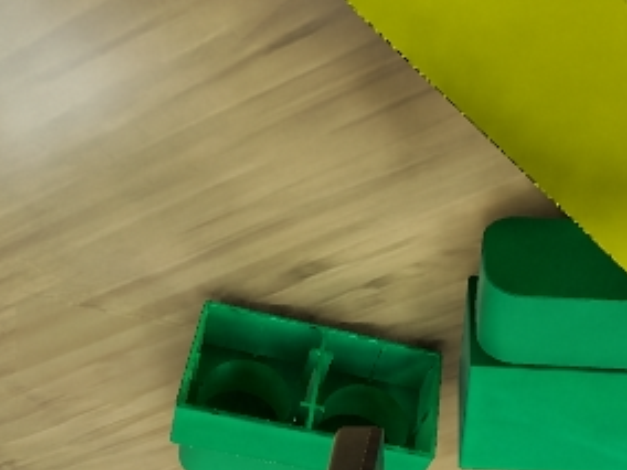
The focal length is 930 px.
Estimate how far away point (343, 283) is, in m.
0.236
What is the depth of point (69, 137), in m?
0.209
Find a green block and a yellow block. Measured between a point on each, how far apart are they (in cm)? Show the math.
Green block: pixel (235, 398), depth ≈ 26.0 cm
Yellow block: pixel (590, 1), depth ≈ 12.3 cm
Gap across the image ≈ 10.7 cm
Depth gap = 26.0 − 12.3 = 13.7 cm
Distance = √(gap across the image² + depth gap²) = √(10.7² + 13.7²) = 17.4 cm
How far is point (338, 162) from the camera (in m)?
0.212
